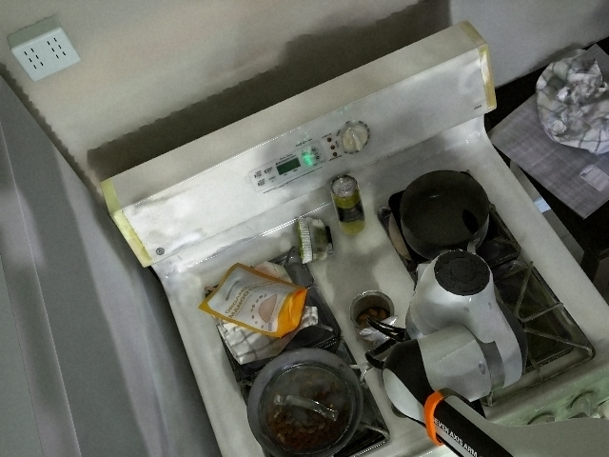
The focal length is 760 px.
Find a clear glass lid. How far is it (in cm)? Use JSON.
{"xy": [306, 398], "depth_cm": 135.6}
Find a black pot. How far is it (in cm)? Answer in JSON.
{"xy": [422, 211], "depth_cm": 151.6}
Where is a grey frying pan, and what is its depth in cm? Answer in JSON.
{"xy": [256, 425], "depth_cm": 134.8}
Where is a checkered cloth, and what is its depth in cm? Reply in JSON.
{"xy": [565, 94], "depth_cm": 177.5}
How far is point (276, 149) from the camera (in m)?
1.410
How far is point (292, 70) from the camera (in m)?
1.582
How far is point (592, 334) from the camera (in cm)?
138.9
